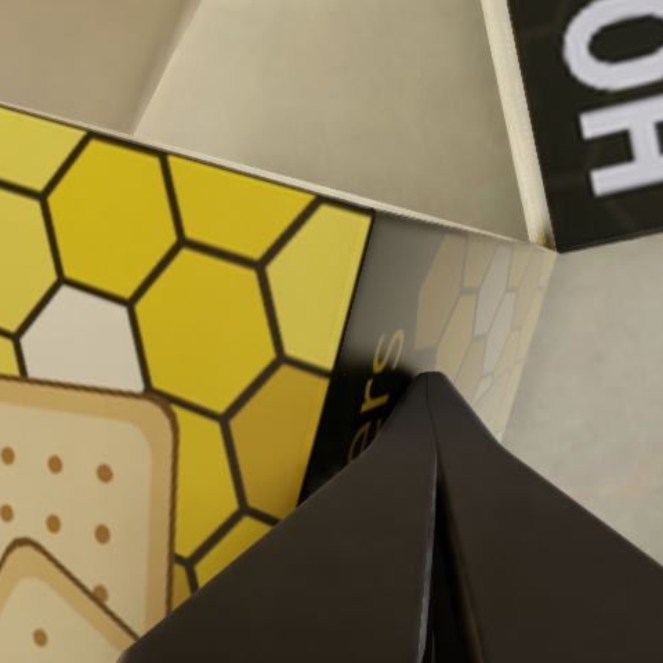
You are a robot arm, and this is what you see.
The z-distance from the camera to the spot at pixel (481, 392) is 168 millimeters.
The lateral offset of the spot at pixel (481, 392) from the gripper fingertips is 12 millimeters right.
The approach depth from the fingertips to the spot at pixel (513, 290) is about 47 millimeters.
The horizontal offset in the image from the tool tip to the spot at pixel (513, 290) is 18 millimeters right.
